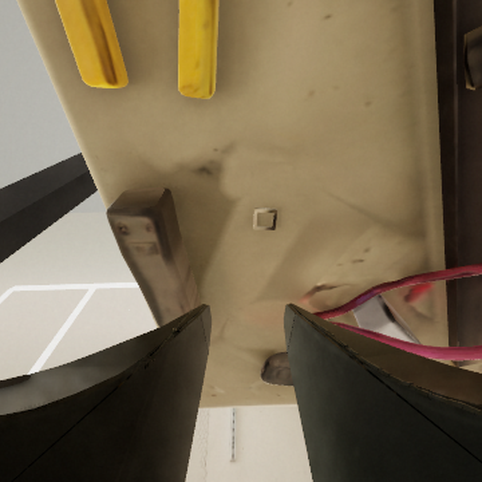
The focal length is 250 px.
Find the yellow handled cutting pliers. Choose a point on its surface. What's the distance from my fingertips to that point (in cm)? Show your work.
Where the fingertips would meet: at (246, 302), depth ~ 9.9 cm
Yellow handled cutting pliers: at (101, 42), depth ~ 8.9 cm
Ahead = object depth - fingertip depth = 8.9 - 9.9 = -1.0 cm
Right of the fingertips ~ -5.2 cm
Down from the fingertips ~ -9.5 cm
Total distance = sqrt(ahead**2 + right**2 + down**2) = sqrt((-1.0)**2 + (-5.2)**2 + (-9.5)**2) = 10.9 cm
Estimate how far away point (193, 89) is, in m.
0.10
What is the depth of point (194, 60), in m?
0.09
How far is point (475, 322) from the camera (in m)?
0.19
